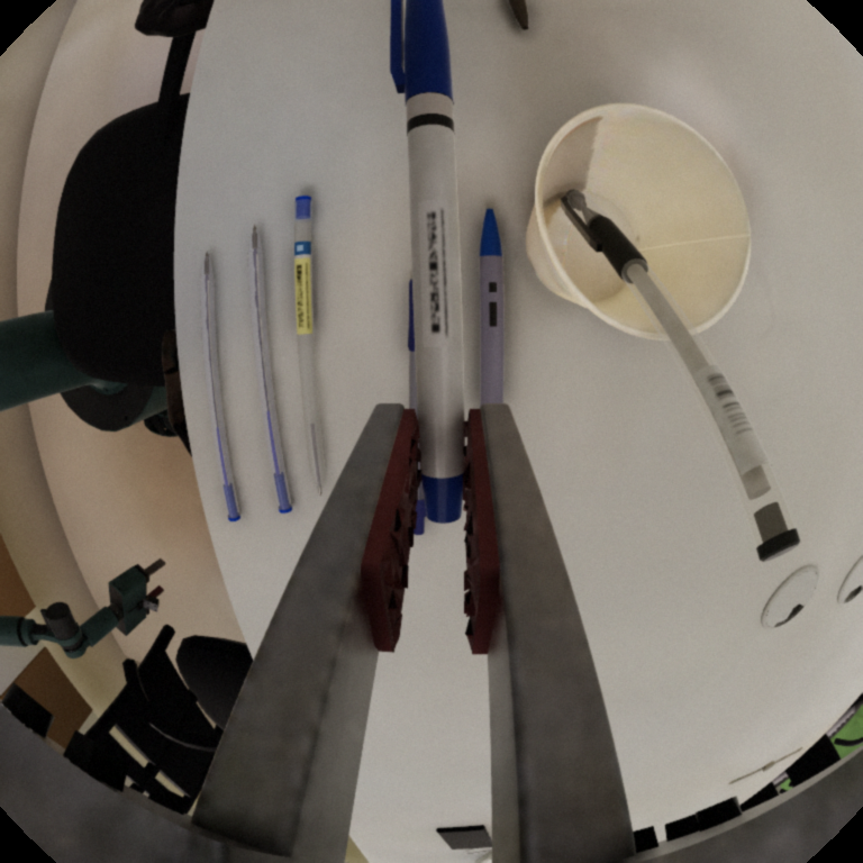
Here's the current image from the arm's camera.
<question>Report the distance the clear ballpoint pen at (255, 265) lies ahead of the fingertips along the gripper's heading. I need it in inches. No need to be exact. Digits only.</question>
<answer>4</answer>
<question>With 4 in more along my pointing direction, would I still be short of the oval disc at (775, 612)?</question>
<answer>no</answer>
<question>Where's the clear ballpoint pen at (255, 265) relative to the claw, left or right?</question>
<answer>left</answer>
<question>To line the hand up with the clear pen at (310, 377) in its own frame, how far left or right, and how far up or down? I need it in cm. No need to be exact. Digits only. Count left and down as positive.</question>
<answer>6, 2</answer>
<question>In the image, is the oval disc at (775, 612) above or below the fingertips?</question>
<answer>below</answer>
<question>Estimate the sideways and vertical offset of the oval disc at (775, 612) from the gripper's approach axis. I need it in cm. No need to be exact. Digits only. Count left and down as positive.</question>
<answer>-27, 19</answer>
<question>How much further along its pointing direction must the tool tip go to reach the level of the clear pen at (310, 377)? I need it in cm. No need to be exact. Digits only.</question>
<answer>9</answer>
